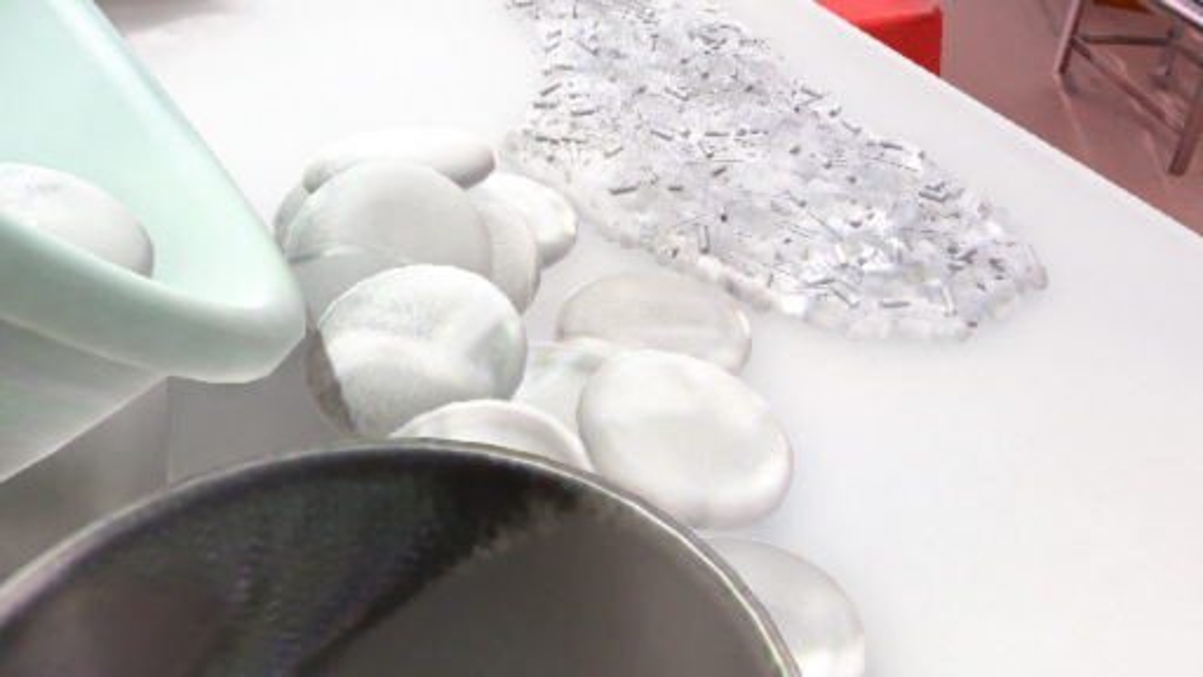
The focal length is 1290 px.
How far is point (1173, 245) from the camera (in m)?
0.350
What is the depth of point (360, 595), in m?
0.166
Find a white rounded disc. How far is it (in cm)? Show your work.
Position in the image: (395, 342)
Endpoints: (305, 377), (518, 315)
Apparent size = √((518 - 305)² + (377 - 315)²) = 222 px
True size ≈ 4.5 cm
Depth = focal length · true size / apparent size = 1290 · 4.5 / 222 = 26.1 cm
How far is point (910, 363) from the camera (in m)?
0.299
